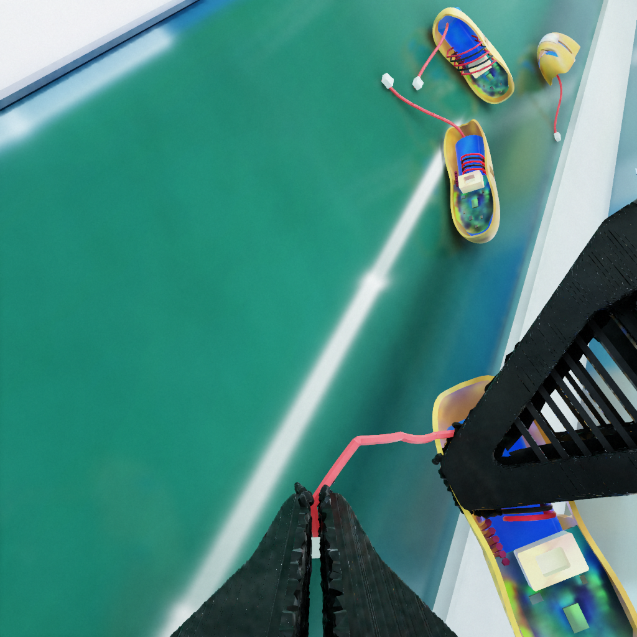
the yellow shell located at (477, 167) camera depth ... 16.5 inches
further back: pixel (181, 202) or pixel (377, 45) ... Pixel (377, 45)
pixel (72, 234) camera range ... 8.4 inches
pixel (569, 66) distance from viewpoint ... 24.7 inches
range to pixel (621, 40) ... 37.6 inches
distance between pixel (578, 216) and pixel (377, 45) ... 11.2 inches
